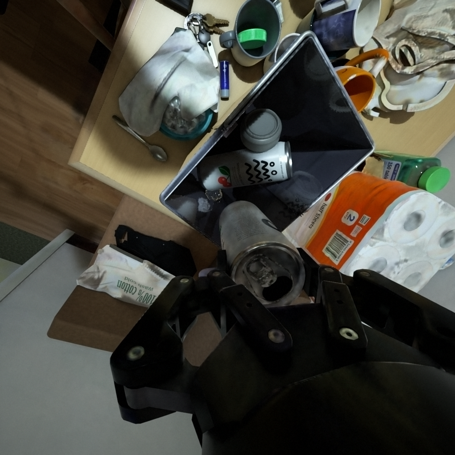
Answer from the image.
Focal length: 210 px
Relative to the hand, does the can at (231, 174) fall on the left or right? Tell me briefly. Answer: Easy: left.
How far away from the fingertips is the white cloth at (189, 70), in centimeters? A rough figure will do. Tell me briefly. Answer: Estimated at 39 cm.
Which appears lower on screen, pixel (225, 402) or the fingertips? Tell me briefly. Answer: Pixel (225, 402) is lower in the photo.
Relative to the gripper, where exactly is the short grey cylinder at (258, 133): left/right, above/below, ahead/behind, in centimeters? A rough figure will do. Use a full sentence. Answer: Move 2 cm to the right, 12 cm up and 15 cm forward.
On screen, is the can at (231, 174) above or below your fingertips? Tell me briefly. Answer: In the camera image, the can at (231, 174) is above the fingertips.
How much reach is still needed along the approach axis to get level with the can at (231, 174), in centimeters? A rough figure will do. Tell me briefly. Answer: The can at (231, 174): 17 cm.
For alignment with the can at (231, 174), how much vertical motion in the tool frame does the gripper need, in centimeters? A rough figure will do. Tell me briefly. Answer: I'd say 6 cm up.
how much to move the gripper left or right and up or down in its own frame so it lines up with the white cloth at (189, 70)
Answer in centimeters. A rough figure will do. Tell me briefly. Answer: Shift 8 cm to the left and 24 cm up.
